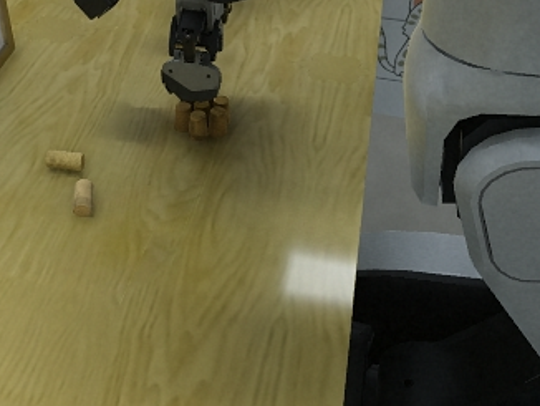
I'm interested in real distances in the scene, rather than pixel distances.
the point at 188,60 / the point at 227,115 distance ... 13.3 centimeters
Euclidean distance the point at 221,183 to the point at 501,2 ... 32.9 centimeters
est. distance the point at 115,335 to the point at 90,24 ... 54.7 centimeters
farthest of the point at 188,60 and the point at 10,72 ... the point at 10,72
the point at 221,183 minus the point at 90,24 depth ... -22.8 centimeters
